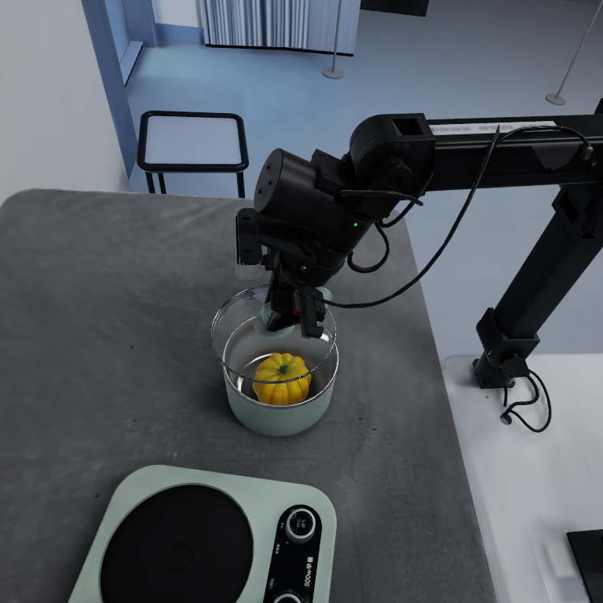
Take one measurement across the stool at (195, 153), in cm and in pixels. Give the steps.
Actual size ≈ 34.4 cm
Edges: (137, 150), (248, 156)
Size in pixels = sqrt((248 - 137)^2 + (156 - 150)^2) = 111 px
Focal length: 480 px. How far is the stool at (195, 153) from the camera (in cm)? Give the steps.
Distance from the camera = focal length * actual size / size in pixels = 480 * 34.4 / 111 = 148.8 cm
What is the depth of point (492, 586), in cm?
59.2
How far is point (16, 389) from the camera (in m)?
0.66
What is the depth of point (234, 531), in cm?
54.2
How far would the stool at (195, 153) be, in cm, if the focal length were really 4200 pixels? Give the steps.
Distance from the camera = focal length * actual size / size in pixels = 4200 * 34.4 / 111 = 1301.6 cm
